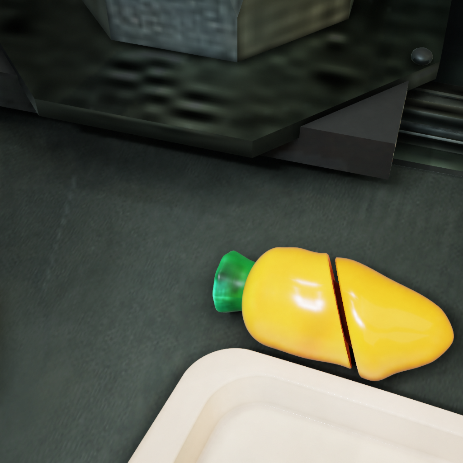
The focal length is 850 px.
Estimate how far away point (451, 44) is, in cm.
39.9
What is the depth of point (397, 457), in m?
0.269
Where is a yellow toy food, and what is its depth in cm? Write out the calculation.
Position in the image: (291, 284)
Edge pixels: (276, 349), (300, 247)
Size in the image = sqrt((300 - 276)**2 + (349 - 247)**2) = 105 px
Physical size ~ 3.4 cm
Depth = focal length * physical size / size in the image = 850 * 3.4 / 105 = 27.5 cm
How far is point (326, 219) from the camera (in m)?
0.333
